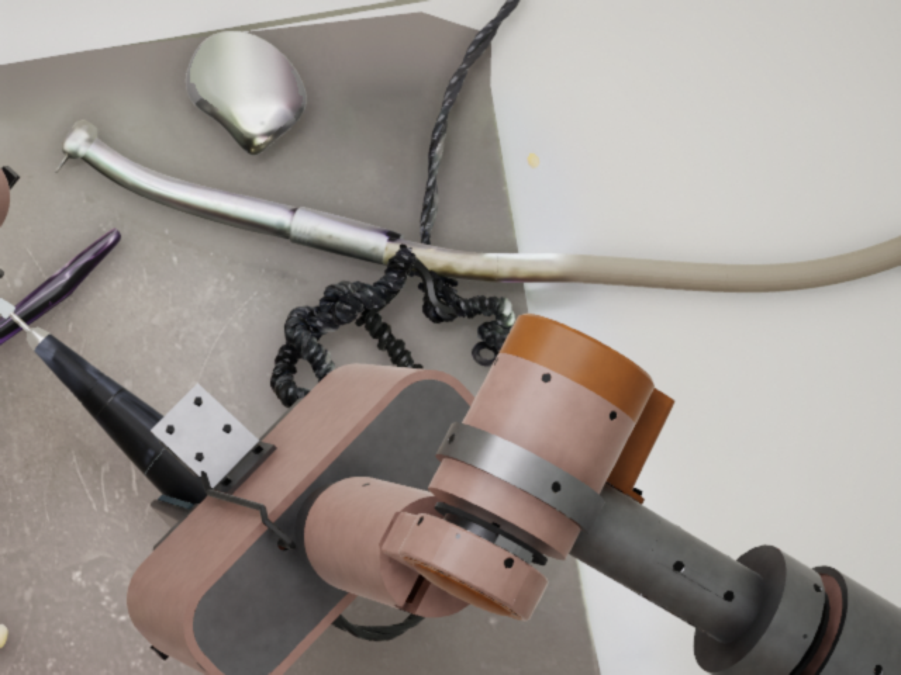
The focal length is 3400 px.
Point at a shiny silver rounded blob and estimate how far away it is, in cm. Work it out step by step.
Location: (249, 78)
Opposite edges: (201, 42), (288, 129)
Span in pixels = √((288 - 201)² + (129 - 42)²) = 123 px
Physical span ≈ 5.7 cm
Distance from the camera = focal length × physical span / span in pixels = 3400 × 5.7 / 123 = 157.6 cm
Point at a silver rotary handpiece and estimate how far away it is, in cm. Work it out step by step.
Location: (180, 191)
Opposite edges: (61, 143), (385, 244)
Span in pixels = √((385 - 61)² + (244 - 143)²) = 339 px
Physical span ≈ 15.4 cm
Distance from the camera = focal length × physical span / span in pixels = 3400 × 15.4 / 339 = 154.5 cm
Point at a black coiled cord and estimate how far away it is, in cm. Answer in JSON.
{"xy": [438, 286], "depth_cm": 152.7}
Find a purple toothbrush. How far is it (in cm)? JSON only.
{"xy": [42, 296], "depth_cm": 152.4}
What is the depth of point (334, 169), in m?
1.56
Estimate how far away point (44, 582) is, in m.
1.50
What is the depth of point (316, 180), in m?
1.56
